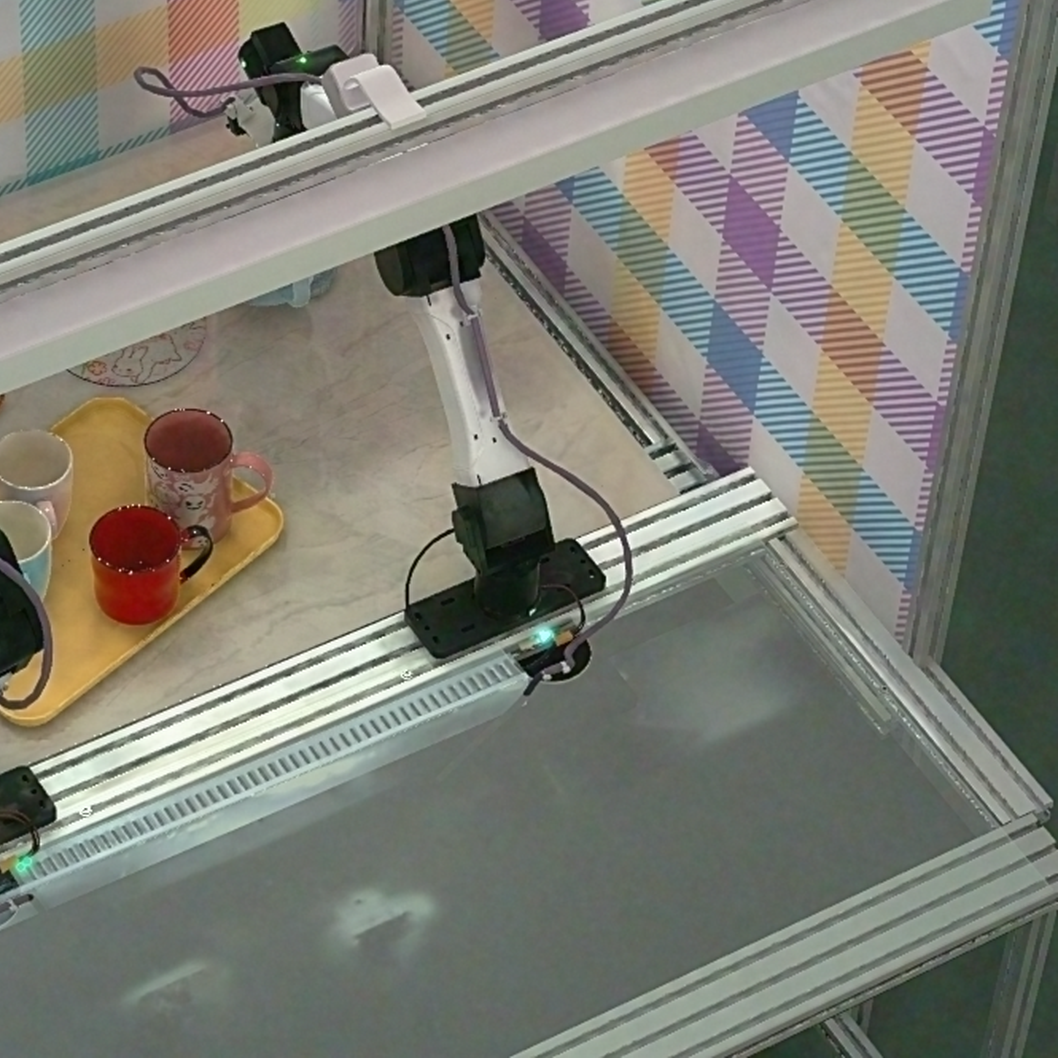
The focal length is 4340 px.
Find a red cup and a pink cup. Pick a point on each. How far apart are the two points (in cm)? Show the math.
Red cup: pixel (151, 589), depth ≈ 422.9 cm
Pink cup: pixel (206, 462), depth ≈ 436.1 cm
Gap in the image plane ≈ 13.2 cm
Depth gap = 436.1 − 422.9 = 13.2 cm
Total distance = √(gap in the image plane² + depth gap²) = √(13.2² + 13.2²) = 18.7 cm
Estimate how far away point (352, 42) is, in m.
4.86
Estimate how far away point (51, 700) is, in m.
4.20
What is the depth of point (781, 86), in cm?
347.1
